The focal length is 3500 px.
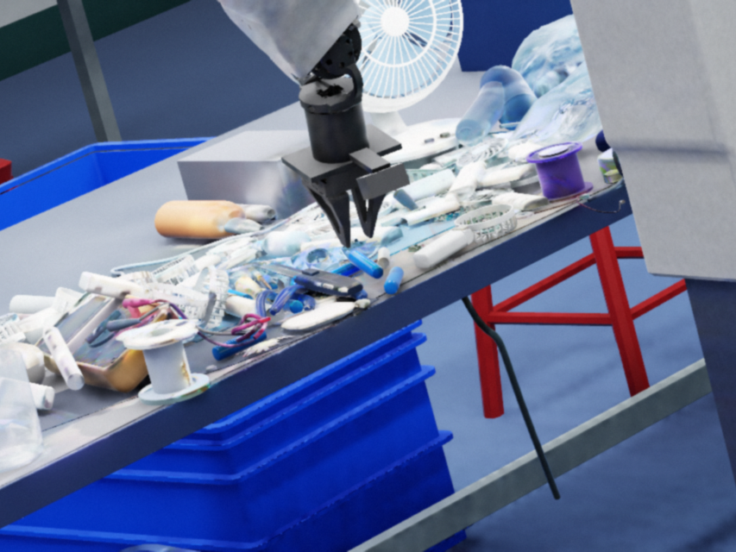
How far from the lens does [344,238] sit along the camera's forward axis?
3483mm

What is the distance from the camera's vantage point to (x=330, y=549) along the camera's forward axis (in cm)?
484.2

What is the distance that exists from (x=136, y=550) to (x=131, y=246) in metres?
0.732

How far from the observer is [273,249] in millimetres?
3664

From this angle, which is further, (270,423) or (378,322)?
(270,423)

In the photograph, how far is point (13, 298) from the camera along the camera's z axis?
3.722m

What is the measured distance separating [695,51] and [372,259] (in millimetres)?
739

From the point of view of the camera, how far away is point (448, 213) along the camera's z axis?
3.678 metres

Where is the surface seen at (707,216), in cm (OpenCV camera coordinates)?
(28.9, -5.1, 298.5)

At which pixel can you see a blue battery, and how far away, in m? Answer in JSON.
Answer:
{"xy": [355, 255], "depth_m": 3.520}

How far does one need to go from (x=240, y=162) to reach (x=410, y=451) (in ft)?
3.778

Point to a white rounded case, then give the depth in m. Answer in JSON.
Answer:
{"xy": [295, 323], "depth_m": 3.379}

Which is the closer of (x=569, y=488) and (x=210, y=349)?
(x=210, y=349)

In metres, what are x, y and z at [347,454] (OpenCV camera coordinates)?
(-0.029, 0.247, 4.866)

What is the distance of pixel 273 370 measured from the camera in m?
3.323

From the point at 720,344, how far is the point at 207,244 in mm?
872

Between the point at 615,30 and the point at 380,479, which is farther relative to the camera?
the point at 380,479

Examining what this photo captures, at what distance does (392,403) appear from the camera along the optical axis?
193.99 inches

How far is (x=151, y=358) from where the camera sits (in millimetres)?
3259
